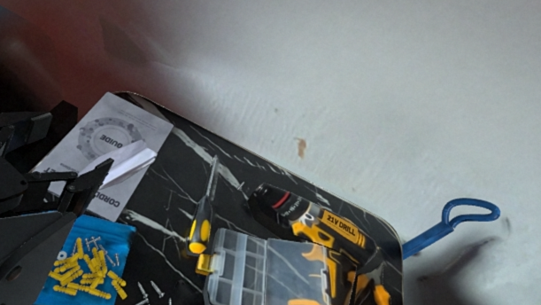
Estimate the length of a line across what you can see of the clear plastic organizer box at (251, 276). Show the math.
Physical span: about 16.7 cm
Edge pixels: (196, 266), (328, 290)
Span in pixels = sqrt((328 - 196)^2 + (290 - 266)^2) = 134 px
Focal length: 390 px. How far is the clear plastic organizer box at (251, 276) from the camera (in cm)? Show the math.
Distance from the camera = focal length * physical span / span in pixels = 390 * 16.7 / 134 = 48.6 cm
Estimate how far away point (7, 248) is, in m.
0.201
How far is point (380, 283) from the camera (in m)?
0.526
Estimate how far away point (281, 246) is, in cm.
49.9
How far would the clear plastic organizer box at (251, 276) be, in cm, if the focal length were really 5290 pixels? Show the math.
Distance from the camera = focal length * physical span / span in pixels = 5290 * 16.7 / 134 = 659.3 cm
